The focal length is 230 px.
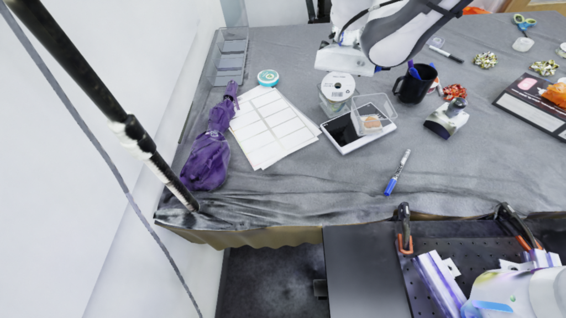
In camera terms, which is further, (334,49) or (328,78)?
(328,78)

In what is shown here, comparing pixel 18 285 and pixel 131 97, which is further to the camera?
pixel 131 97

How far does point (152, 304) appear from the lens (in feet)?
1.899

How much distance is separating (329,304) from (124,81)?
0.616 metres

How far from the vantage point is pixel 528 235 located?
1.600 ft

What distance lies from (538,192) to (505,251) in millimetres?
207

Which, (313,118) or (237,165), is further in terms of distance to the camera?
(313,118)

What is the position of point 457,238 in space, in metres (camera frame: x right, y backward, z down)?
(0.383, -0.514, 0.174)

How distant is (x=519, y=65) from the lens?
84.1 cm

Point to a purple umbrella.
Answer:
[204,155]

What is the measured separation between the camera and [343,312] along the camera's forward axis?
460 mm

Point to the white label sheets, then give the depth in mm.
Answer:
(257, 124), 744 mm

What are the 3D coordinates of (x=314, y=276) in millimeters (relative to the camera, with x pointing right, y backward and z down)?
(156, -1145, 575)

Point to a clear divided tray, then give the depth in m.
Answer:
(227, 50), 0.962 m

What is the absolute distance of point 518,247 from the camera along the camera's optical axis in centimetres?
49.8

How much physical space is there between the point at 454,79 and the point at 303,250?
985mm

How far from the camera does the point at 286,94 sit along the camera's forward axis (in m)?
0.821

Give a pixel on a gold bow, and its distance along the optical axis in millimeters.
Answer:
(544, 67), 794 millimeters

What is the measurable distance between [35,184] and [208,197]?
33.9 centimetres

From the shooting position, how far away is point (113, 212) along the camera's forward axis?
0.433m

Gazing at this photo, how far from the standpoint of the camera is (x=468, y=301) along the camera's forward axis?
40.1cm
